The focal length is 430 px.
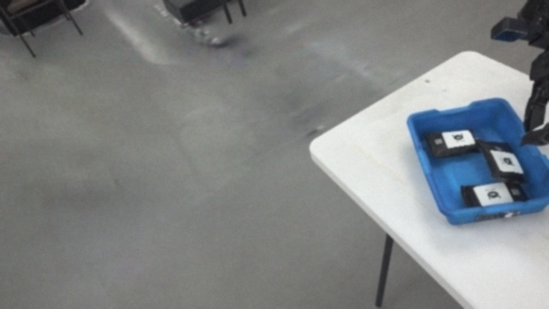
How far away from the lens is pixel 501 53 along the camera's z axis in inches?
96.23

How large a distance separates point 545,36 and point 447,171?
353mm

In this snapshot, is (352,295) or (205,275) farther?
(205,275)

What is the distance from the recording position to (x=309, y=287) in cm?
171.9

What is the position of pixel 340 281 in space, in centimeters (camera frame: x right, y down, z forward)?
(26.4, 50.5, 170.5)

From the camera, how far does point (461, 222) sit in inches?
35.34

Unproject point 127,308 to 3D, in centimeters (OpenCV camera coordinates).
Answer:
(-63.5, 66.5, 185.5)

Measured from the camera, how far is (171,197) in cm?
226.6

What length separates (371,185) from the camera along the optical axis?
104.4 cm

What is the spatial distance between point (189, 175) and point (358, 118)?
135.1 centimetres

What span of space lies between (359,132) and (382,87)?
4.584 ft

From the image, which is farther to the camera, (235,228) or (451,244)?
(235,228)

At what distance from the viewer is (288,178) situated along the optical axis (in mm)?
2160

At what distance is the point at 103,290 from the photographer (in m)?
1.952

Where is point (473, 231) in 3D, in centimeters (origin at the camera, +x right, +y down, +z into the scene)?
(41.5, 16.0, 89.7)

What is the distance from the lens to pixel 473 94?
117.8cm

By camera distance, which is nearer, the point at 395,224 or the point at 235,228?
the point at 395,224

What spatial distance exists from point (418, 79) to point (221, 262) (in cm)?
115.0

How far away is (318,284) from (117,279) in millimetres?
939

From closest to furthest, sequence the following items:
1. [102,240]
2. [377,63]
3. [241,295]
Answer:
[241,295] < [102,240] < [377,63]

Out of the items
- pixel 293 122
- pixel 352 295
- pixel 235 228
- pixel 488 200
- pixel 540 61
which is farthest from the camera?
pixel 293 122

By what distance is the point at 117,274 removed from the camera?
78.65 inches

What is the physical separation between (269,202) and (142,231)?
25.85 inches
